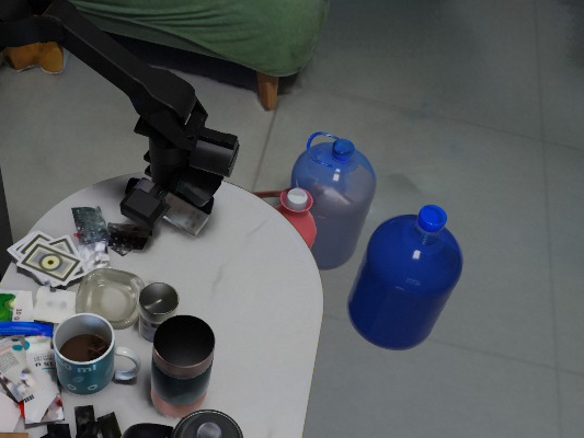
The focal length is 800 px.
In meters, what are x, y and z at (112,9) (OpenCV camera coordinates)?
(-0.463, -0.541, 2.084)

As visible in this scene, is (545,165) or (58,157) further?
(545,165)

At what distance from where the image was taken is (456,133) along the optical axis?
2344mm

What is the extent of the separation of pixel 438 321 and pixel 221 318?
79.1cm

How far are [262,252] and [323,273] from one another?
23.62 inches

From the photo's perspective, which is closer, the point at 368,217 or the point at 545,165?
the point at 368,217

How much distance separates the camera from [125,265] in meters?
1.293

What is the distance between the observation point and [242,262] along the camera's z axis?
1.333 m

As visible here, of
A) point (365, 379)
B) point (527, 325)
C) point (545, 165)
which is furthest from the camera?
point (545, 165)

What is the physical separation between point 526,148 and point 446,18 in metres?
0.624

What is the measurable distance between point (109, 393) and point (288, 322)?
0.968ft

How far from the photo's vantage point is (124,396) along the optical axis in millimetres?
1147

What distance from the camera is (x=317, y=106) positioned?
232.0cm

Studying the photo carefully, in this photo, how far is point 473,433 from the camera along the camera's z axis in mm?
1720

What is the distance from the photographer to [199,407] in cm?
114.7

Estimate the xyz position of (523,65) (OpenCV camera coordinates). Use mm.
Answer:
(758, -505, 2616)

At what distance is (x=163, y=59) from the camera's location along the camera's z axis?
7.696 ft
